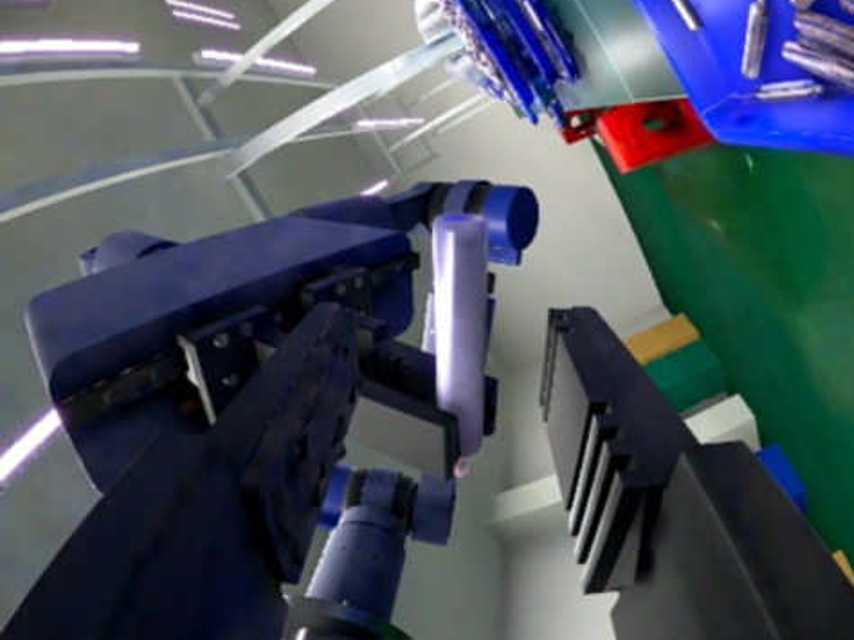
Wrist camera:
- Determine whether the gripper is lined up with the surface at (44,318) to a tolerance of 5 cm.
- nope
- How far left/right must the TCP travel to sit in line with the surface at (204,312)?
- From here, 7 cm to the left.
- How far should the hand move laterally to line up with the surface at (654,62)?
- That's 19 cm to the right.
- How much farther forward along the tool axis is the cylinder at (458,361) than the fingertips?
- It's 2 cm.
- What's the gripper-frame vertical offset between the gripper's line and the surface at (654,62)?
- Approximately 11 cm up.
